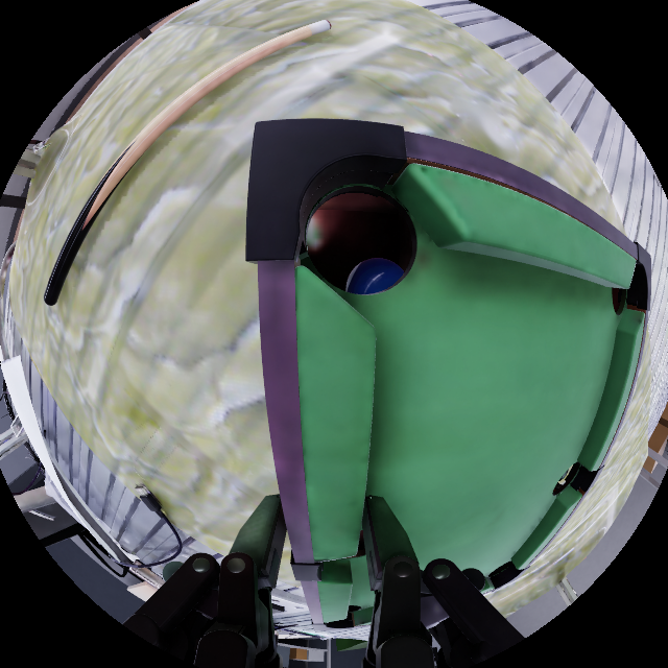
The distance from the camera to the spot at (164, 548) is 0.20 metres.
The distance from the camera to the black cable at (154, 504) is 0.17 metres.
The distance from the camera to the mini pool table at (440, 388) is 0.08 metres.
The distance from the camera to the spot at (468, 331) is 0.08 metres.
